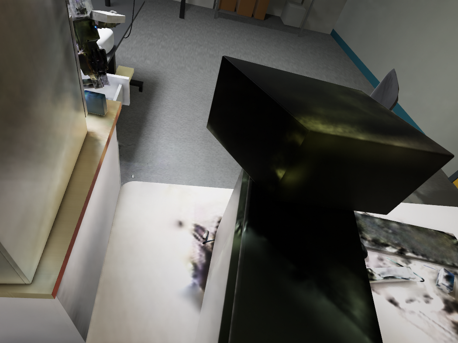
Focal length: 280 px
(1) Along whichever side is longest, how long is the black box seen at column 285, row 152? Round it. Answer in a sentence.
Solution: Physically, the black box seen at column 285, row 152 is about 42 centimeters in length.
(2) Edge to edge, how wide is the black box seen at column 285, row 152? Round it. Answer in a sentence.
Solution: The true width of the black box seen at column 285, row 152 is 23 centimeters.
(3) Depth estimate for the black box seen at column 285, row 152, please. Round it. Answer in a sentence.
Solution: The black box seen at column 285, row 152 is at a depth of 45 centimeters.
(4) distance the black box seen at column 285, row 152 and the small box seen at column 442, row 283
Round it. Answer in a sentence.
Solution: The actual distance between the black box seen at column 285, row 152 and the small box seen at column 442, row 283 is close to 89 centimeters.
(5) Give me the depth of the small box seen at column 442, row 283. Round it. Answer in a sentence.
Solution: The range from the camera to the small box seen at column 442, row 283 is 92 centimeters.
